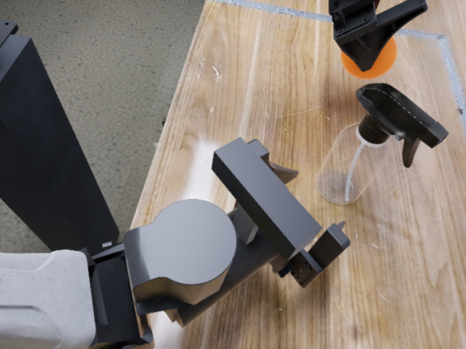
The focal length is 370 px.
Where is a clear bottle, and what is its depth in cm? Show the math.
Location: (353, 176)
Edges: (328, 152), (373, 178)
Apparent span = sqrt((373 - 328)**2 + (178 - 152)**2) = 52 px
Physical span ~ 5.8 cm
Distance = focal length * physical span / apparent span = 370 * 5.8 / 52 = 41.3 cm
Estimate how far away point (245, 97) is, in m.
0.57
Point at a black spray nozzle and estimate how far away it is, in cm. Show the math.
Location: (398, 116)
Edges: (355, 94), (418, 144)
Apparent span = sqrt((418 - 355)**2 + (144 - 94)**2) = 80 px
Physical span ~ 7.7 cm
Distance = focal length * physical span / apparent span = 370 * 7.7 / 80 = 35.6 cm
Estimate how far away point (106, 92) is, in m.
1.68
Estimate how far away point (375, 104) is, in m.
0.36
